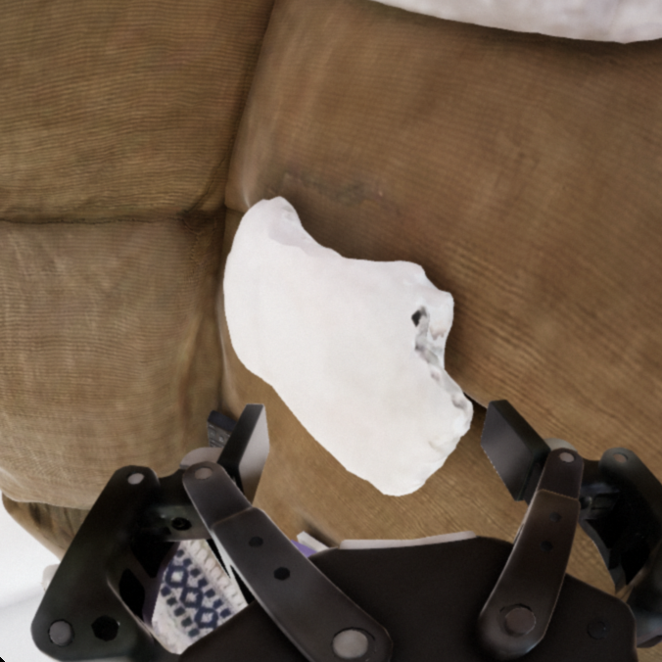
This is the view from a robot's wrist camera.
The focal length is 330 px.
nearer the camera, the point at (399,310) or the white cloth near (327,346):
The point at (399,310)
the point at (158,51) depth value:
15.4 centimeters
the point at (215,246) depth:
30.6 centimeters
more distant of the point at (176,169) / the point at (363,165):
The point at (176,169)
